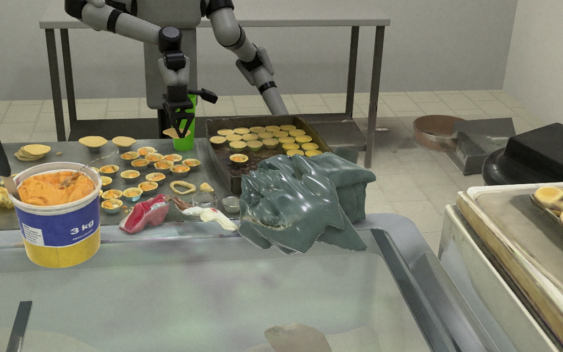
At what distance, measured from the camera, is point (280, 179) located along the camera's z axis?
5.501 ft

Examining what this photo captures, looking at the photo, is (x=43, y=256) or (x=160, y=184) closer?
(x=43, y=256)

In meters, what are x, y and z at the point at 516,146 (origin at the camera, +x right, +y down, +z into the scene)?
(0.813, -0.104, 2.497)

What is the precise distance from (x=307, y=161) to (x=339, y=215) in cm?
16.5

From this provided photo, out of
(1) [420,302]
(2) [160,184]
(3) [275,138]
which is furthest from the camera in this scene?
(3) [275,138]

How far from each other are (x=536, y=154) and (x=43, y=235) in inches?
64.44

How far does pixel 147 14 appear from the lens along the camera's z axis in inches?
87.71

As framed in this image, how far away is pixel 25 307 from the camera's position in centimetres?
146.8

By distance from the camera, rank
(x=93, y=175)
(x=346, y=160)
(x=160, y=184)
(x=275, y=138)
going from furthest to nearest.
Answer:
(x=275, y=138) → (x=160, y=184) → (x=346, y=160) → (x=93, y=175)

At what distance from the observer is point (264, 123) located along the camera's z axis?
232.3cm

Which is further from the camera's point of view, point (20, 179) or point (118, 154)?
point (118, 154)

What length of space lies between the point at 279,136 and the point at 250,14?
1.685 meters

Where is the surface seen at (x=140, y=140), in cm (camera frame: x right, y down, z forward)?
(-43.9, -11.1, 224.9)

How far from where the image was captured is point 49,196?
1551 millimetres

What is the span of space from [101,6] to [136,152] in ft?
1.400

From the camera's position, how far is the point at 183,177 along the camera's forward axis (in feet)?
6.648

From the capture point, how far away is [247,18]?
3686mm

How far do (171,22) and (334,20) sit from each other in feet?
5.413

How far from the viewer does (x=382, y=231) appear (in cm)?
178.4

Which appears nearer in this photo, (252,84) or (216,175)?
(216,175)

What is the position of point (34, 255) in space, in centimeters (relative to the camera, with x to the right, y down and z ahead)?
(-54.5, 17.5, 159.2)

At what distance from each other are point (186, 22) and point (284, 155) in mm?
655

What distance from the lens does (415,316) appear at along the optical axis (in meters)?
1.480
